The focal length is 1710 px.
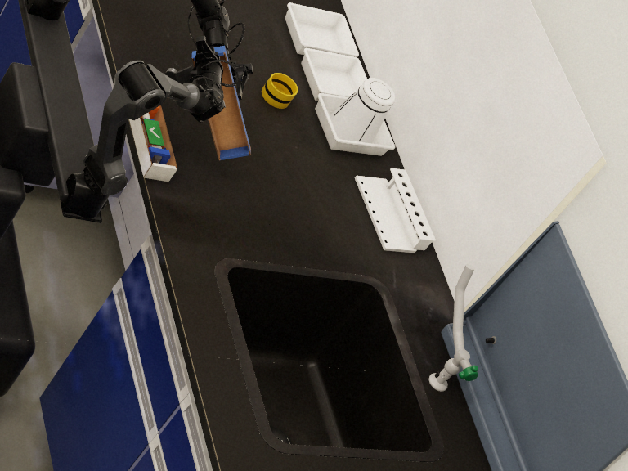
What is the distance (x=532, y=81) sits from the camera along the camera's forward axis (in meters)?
4.16

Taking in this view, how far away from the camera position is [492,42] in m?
4.31

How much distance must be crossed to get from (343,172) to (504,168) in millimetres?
453

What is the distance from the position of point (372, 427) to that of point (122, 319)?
26.08 inches

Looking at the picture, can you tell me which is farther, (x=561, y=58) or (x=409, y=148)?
(x=409, y=148)

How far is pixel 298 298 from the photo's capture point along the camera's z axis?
4175 mm

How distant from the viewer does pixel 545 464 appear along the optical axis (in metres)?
3.94

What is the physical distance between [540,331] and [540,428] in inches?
8.97

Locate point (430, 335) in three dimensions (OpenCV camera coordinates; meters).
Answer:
(0.286, 0.246, 4.193)

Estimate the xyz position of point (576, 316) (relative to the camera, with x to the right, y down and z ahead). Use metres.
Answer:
(0.601, 0.185, 3.911)

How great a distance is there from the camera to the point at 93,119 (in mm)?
4835

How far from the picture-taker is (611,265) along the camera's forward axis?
3.85 metres

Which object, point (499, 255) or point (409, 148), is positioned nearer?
point (499, 255)

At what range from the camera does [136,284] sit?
407.2cm

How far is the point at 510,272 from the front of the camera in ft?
13.55

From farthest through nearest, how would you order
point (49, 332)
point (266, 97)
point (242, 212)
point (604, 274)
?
point (49, 332) → point (266, 97) → point (242, 212) → point (604, 274)

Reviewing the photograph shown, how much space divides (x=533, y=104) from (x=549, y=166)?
0.572 ft
